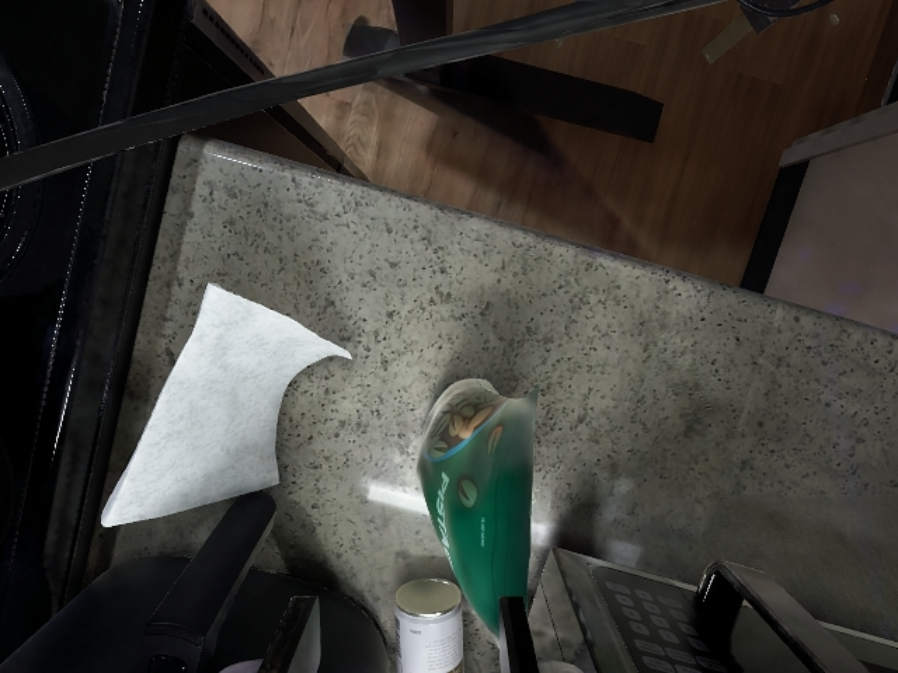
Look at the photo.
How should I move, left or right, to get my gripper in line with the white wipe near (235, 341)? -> left
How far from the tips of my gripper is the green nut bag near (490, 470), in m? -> around 0.133 m
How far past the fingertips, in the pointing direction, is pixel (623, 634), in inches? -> around 5.9 in
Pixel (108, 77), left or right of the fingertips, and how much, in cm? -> 20.6 cm left
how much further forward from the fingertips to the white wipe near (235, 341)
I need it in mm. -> around 180 mm
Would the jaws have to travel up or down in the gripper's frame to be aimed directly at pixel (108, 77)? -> up
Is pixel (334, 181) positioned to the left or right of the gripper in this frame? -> left
